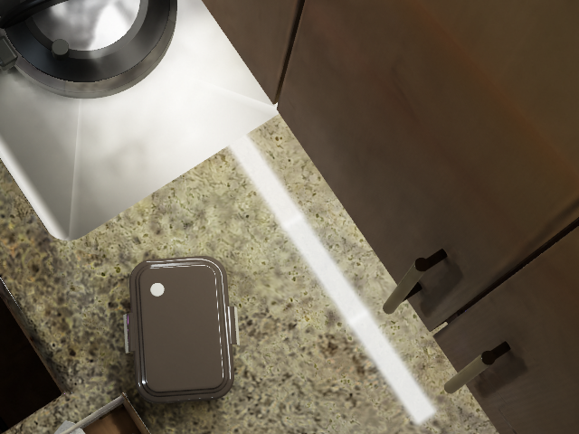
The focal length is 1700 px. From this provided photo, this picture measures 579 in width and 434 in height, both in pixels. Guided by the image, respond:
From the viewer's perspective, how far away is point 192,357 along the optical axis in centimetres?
213.1

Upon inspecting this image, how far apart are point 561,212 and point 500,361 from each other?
0.38m

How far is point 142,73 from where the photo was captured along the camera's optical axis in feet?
7.88

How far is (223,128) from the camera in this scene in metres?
2.43

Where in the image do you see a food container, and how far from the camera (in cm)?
[189, 336], 213.7 cm

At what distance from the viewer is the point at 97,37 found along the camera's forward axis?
2.38m

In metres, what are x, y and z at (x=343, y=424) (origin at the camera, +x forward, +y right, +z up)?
(2.202, 0.070, -0.269)

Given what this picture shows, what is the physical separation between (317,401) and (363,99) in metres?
0.89

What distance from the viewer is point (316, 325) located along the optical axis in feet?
7.31

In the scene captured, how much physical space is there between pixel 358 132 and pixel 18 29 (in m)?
1.05

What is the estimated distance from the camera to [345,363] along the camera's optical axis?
2220 mm

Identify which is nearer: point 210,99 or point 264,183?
point 264,183

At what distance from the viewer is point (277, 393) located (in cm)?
220.5

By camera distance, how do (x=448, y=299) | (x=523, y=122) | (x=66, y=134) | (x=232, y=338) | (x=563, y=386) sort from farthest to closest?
(x=66, y=134), (x=232, y=338), (x=448, y=299), (x=563, y=386), (x=523, y=122)

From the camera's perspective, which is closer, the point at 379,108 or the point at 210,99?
the point at 379,108

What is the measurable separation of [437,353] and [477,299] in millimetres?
667

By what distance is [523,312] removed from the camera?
131.9 cm

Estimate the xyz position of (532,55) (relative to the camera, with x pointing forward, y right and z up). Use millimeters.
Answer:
(1000, 143, 95)
